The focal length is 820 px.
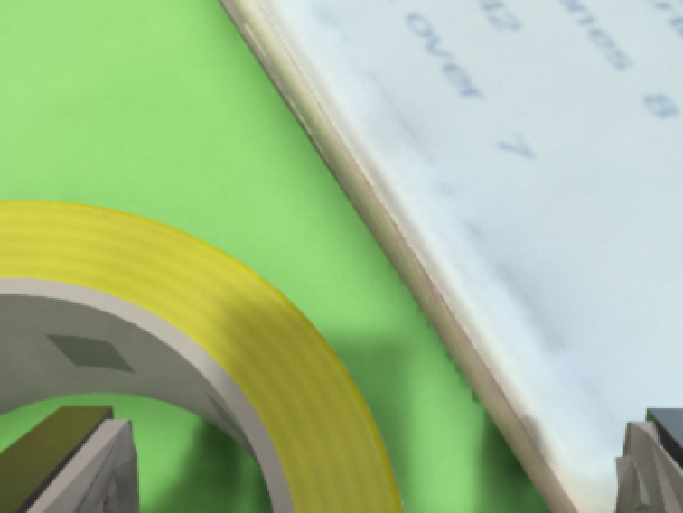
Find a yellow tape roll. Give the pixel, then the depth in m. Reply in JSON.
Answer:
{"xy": [152, 297], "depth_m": 0.112}

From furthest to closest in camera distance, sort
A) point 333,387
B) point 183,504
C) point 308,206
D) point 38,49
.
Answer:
point 38,49, point 308,206, point 183,504, point 333,387

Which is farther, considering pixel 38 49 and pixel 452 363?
pixel 38 49

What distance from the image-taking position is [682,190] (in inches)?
5.63

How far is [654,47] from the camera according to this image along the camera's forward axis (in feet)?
0.517

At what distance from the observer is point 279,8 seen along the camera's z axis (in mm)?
164

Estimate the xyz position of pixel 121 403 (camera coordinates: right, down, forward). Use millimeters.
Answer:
(-40, 27, 150)

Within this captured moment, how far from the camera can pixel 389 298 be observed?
6.19 inches

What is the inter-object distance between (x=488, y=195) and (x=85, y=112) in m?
0.091

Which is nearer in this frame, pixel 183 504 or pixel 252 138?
pixel 183 504

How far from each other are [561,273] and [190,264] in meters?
0.062

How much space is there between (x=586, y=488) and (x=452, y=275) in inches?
1.59

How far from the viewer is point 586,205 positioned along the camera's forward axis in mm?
142

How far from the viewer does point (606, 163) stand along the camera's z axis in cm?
14.6

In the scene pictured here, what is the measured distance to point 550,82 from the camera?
0.507 ft

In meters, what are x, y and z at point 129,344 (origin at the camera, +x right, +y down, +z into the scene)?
(-0.031, 0.013, 0.121)

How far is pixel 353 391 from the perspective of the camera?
0.104m

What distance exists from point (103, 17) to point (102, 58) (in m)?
0.012
